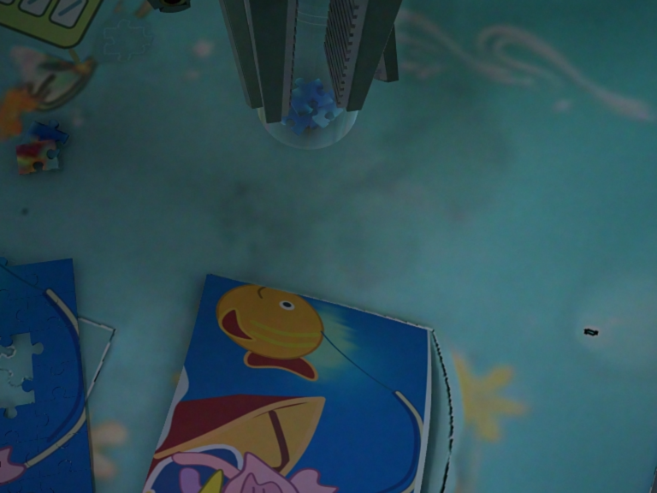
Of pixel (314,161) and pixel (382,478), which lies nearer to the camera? pixel (382,478)
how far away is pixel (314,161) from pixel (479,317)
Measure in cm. 10.4 cm
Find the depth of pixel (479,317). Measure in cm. 40.8 cm
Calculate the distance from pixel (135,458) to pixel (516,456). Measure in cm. 16.1 cm
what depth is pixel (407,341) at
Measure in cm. 39.7 cm
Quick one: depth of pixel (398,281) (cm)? 41.0 cm
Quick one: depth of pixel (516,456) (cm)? 39.0 cm
